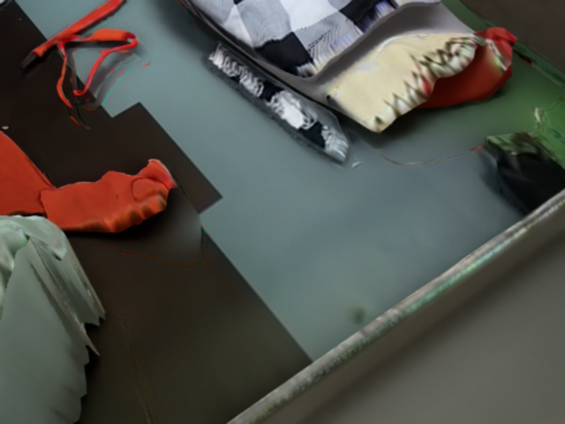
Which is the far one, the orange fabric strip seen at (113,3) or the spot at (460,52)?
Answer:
the orange fabric strip seen at (113,3)
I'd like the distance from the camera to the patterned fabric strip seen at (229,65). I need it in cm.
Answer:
around 30.8 centimetres
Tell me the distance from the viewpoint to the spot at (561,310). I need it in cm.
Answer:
around 23.7 centimetres
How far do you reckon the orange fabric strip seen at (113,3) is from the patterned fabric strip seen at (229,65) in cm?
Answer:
around 10.6 centimetres
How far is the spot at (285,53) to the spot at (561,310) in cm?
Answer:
around 20.8 centimetres
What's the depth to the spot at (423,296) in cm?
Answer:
around 19.6 centimetres
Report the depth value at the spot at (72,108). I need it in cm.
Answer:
around 28.7 centimetres
